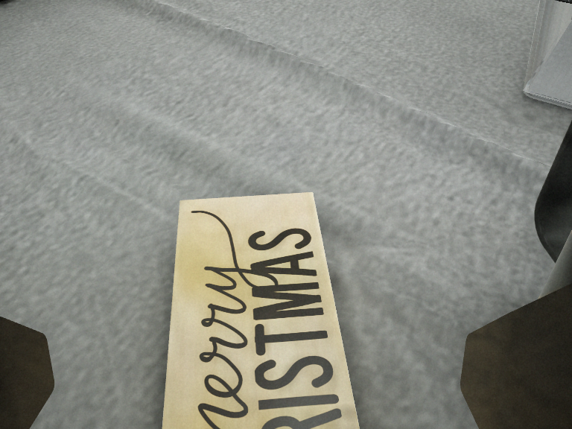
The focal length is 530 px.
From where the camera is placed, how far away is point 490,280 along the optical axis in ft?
0.665

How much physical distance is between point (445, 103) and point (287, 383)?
0.670ft

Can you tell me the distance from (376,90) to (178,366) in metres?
0.202

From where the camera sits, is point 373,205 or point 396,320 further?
point 373,205

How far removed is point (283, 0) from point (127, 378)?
318 mm

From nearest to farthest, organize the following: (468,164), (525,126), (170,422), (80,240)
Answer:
(170,422)
(80,240)
(468,164)
(525,126)

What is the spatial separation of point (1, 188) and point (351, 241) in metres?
0.161

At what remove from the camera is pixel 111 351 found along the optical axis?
0.589 ft

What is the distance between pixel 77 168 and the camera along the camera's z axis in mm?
249

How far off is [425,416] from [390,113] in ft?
0.548

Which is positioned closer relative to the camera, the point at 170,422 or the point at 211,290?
the point at 170,422

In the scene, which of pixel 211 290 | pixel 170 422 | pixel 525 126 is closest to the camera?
pixel 170 422

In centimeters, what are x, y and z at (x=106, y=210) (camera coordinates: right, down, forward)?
(-7.7, -0.2, 22.9)

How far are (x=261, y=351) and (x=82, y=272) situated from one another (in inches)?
3.62

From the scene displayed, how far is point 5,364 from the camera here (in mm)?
81

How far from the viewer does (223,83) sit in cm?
31.1

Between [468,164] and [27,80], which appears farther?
[27,80]

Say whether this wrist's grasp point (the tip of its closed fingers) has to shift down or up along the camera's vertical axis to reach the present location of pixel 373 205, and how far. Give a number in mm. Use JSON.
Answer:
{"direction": "up", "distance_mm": 30}

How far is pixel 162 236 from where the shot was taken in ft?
0.713

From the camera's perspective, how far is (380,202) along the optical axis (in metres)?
0.233

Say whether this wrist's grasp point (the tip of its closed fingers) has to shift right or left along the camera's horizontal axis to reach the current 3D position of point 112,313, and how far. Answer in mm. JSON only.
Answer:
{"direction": "left", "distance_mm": 57}

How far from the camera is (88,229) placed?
0.733 ft

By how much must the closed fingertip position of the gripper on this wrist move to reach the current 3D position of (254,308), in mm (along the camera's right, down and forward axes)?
(-4, 3, 66)

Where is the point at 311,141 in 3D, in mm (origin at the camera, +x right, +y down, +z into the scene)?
(13, -37, 269)

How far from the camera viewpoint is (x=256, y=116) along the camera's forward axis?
28.3 centimetres

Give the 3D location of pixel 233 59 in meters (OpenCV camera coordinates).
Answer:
(-0.033, -0.098, 0.335)

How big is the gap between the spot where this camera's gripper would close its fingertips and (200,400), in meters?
0.052
